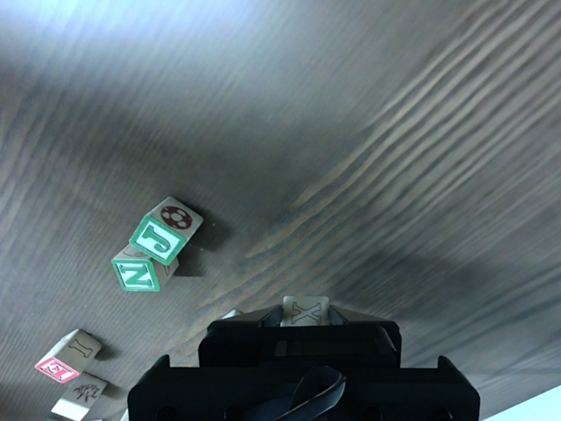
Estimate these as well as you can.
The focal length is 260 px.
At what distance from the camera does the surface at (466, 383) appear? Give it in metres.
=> 0.07
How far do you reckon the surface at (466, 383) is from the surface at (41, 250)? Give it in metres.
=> 0.31
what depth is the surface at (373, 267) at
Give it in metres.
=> 0.21
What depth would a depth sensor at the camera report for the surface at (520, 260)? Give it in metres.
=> 0.19
